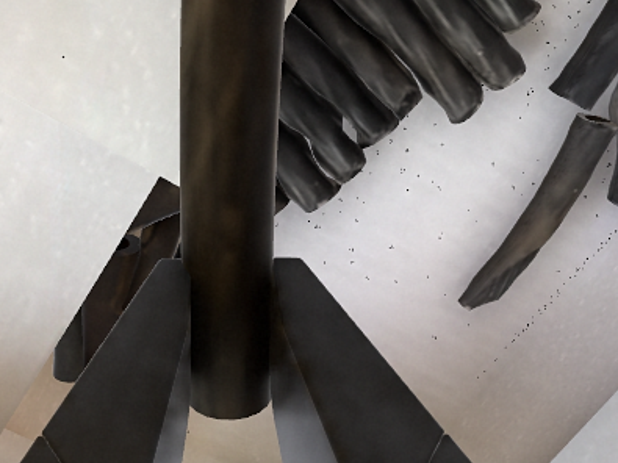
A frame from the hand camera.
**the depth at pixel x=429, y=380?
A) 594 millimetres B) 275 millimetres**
B

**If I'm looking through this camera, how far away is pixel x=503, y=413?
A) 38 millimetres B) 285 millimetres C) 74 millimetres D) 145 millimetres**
B

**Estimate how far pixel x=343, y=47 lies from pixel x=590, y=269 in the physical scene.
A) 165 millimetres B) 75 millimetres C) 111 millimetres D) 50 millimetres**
C

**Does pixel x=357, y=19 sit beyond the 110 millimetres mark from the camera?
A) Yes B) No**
A

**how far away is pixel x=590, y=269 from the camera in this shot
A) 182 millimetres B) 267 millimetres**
B

